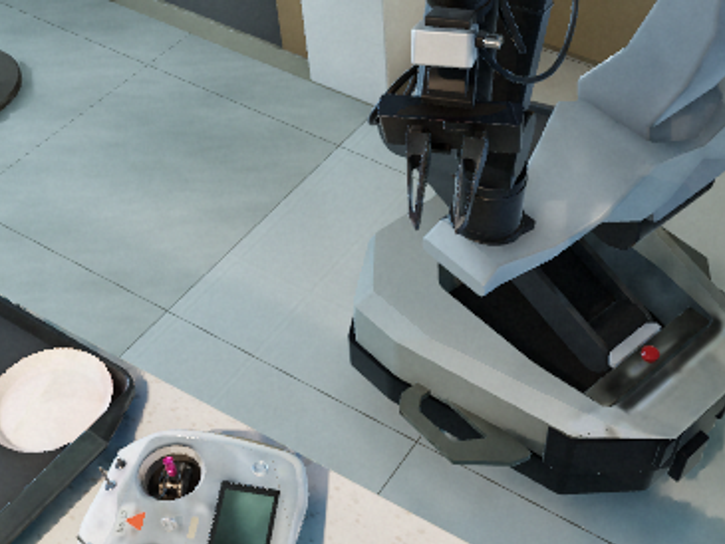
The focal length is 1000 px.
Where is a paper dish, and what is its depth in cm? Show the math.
Position in the image: (30, 421)
Opposite edges: (1, 444), (91, 354)
Size in pixels = sqrt((91 - 1)^2 + (444 - 354)^2) = 127 px
Actual size ≈ 10.4 cm
Distance from the camera = focal length * actual size / size in pixels = 1000 * 10.4 / 127 = 81.9 cm
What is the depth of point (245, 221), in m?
2.212
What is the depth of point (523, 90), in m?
1.030
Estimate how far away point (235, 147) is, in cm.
237.2
